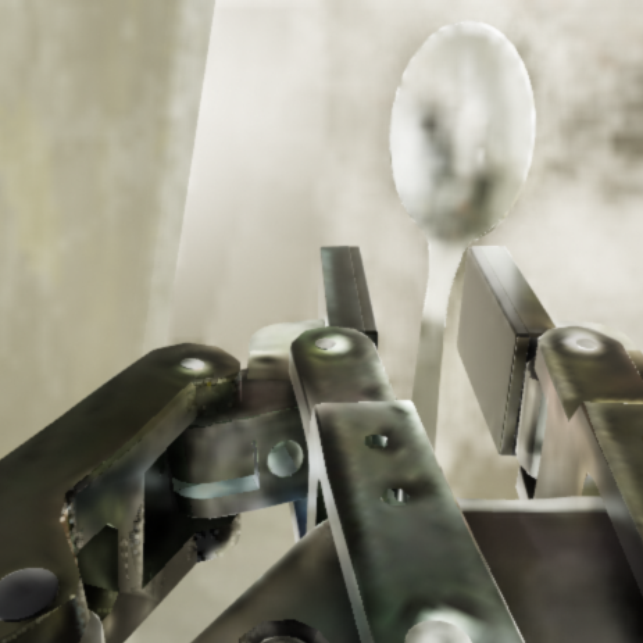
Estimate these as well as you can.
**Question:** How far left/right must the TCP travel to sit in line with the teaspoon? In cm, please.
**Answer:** 1.5cm right

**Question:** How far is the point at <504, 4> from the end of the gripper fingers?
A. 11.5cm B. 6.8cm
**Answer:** B.

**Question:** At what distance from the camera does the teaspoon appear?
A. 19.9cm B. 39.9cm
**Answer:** A.

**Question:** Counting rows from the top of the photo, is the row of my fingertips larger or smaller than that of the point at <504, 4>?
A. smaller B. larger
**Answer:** B.

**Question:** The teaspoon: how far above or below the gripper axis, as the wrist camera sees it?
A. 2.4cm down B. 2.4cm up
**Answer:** B.

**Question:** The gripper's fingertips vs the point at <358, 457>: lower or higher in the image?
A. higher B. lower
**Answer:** A.

